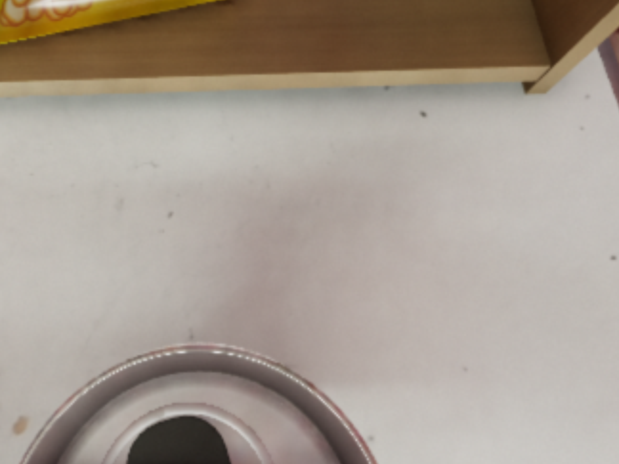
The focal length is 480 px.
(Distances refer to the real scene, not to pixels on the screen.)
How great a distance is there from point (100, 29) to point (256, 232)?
130 millimetres

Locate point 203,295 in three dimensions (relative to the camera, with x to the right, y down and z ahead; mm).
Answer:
(-52, 30, 215)

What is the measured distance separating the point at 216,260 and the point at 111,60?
113 mm

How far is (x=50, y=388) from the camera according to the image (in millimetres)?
185

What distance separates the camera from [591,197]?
0.278 m

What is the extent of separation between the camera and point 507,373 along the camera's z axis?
235 millimetres

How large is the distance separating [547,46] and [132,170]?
0.219 meters

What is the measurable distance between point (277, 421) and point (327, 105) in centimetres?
21.8

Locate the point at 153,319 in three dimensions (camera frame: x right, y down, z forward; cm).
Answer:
(-7.4, 4.0, 20.6)

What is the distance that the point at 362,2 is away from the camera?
0.267 m

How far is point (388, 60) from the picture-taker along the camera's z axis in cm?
25.7

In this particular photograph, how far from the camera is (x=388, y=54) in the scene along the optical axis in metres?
0.259

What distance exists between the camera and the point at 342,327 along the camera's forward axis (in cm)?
22.5

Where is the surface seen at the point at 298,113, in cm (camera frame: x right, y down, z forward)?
(-1.1, -6.2, 26.1)

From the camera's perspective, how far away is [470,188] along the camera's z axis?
0.872 ft

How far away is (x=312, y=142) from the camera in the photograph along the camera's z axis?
256 millimetres
